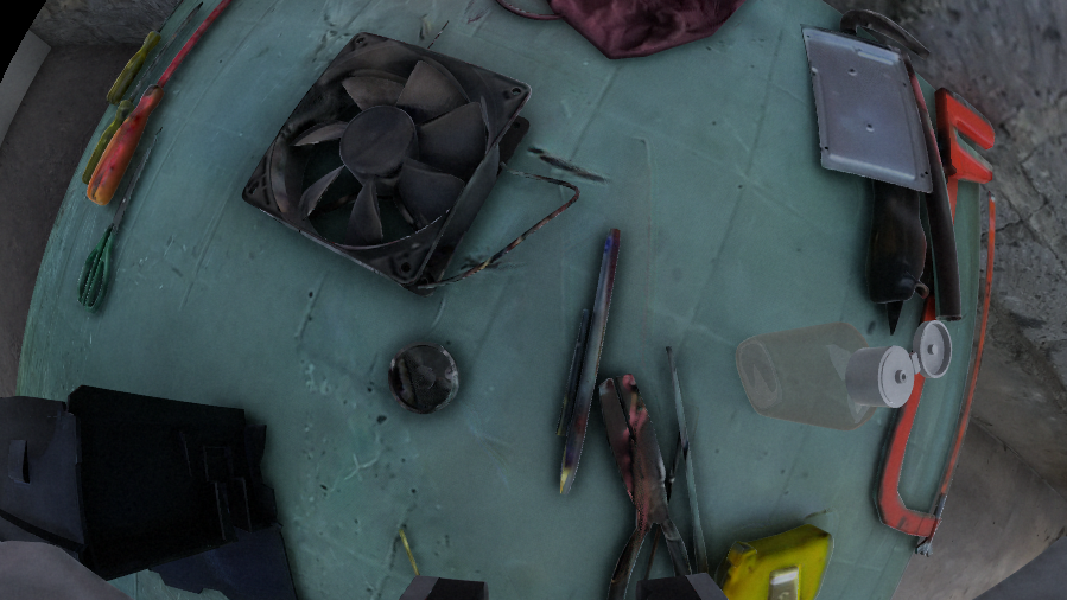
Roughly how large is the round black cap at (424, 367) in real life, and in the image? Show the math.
Actual span ≈ 3.6 cm
Edges: (424, 341), (424, 413)
Span in the image = 413 - 341 = 72 px
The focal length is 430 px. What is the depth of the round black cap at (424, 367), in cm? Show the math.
Distance from the camera = focal length · actual span / span in the image = 430 · 3.6 / 72 = 21.5 cm
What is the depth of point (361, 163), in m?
0.181
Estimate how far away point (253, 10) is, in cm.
21.8
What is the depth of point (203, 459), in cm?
15.5
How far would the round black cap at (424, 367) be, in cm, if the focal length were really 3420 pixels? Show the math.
Distance from the camera = focal length · actual span / span in the image = 3420 · 3.6 / 72 = 171.0 cm
